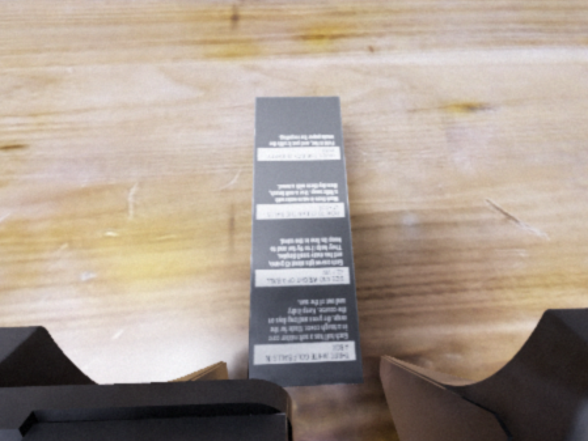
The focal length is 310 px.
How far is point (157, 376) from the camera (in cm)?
15.1
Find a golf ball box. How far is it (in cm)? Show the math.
Position in the image: (309, 144)
Edge pixels: (299, 96), (305, 385)
Apparent size = √((305 − 299)² + (385 − 96)²) = 289 px
Actual size ≈ 12.7 cm
Depth = focal length × actual size / apparent size = 310 × 12.7 / 289 = 13.6 cm
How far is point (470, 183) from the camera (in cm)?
19.0
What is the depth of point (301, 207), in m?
0.138
